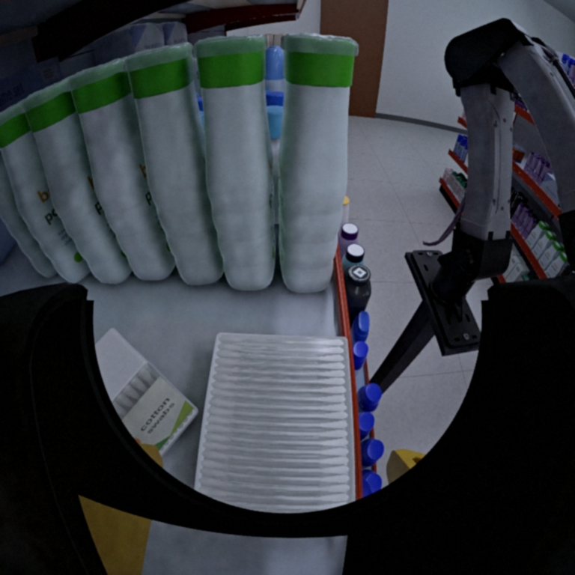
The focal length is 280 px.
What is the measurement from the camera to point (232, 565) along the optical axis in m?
0.103

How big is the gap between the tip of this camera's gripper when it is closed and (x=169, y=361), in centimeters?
12.1

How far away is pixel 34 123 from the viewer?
110 millimetres

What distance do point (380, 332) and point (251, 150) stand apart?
1.410 metres

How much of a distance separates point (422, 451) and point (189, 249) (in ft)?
4.287

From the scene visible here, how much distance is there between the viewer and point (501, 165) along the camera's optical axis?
0.825 ft

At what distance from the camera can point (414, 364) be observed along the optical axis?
129.5 centimetres

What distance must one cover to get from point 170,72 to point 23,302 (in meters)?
0.154

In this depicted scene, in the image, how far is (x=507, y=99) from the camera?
21.6 centimetres

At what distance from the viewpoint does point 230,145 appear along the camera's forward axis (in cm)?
13.5

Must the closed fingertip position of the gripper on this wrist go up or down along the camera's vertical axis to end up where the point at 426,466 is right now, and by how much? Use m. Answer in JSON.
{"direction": "up", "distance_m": 0.057}

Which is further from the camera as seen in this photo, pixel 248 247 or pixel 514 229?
pixel 514 229

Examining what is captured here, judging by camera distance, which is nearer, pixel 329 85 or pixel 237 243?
pixel 329 85

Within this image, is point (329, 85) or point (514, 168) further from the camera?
point (514, 168)

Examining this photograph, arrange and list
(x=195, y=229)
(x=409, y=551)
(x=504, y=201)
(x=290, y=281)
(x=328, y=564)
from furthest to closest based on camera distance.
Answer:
(x=504, y=201), (x=290, y=281), (x=195, y=229), (x=328, y=564), (x=409, y=551)

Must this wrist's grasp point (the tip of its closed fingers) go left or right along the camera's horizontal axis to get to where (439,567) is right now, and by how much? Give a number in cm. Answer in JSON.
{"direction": "right", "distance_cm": 1.8}

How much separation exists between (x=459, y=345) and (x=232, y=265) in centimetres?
35.3

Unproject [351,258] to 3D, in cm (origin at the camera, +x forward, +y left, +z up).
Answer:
(49.9, -11.5, 5.2)

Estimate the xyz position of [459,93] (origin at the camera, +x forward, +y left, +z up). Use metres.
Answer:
(0.253, -0.217, 0.245)

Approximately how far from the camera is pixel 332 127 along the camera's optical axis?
0.127 m

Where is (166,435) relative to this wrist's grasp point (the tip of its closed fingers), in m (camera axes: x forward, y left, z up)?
(0.042, 0.062, -0.016)

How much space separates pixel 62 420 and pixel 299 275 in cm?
19.3

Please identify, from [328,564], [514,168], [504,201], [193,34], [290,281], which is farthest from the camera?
[514,168]

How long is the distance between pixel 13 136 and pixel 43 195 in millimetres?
57

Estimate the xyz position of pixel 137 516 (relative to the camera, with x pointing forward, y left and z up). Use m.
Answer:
(0.068, 0.053, -0.082)

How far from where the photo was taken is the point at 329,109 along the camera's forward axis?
0.120 m

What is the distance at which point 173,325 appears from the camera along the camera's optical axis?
0.204 m
